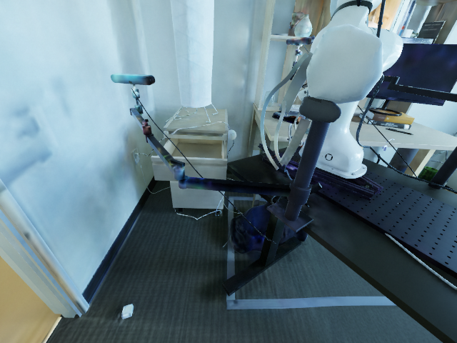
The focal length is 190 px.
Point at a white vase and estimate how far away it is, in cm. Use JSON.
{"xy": [303, 25], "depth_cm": 124.7}
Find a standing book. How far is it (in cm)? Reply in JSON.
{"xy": [409, 11], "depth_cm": 119.8}
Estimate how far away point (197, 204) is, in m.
1.46
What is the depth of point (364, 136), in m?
1.10
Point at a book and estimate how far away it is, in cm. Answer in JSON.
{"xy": [402, 120], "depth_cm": 126.5}
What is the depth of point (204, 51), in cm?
108.3
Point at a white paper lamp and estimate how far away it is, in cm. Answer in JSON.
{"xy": [195, 95], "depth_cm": 116.6}
